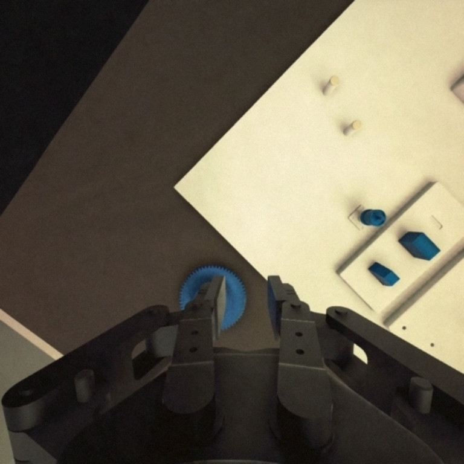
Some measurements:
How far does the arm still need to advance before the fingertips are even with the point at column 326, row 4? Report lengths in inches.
Along where the gripper points, the separation between its tips and the point at column 326, row 4 is 4.5 in.
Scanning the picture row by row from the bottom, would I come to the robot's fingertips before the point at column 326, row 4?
Yes.
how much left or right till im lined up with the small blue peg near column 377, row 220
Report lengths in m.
The left-right offset of the small blue peg near column 377, row 220 with respect to the end effector is 0.105 m right.
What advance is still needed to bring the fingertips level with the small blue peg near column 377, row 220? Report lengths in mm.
The axial distance from the jaws to the small blue peg near column 377, row 220 is 60 mm.
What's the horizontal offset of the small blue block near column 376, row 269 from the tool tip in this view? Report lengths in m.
The TCP must translate sideways to align with the small blue block near column 376, row 269, by 0.111 m right.
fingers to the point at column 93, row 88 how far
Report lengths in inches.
The point at column 93, row 88 lies roughly 9.0 in from the fingertips.
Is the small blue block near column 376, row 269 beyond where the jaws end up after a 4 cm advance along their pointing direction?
Yes
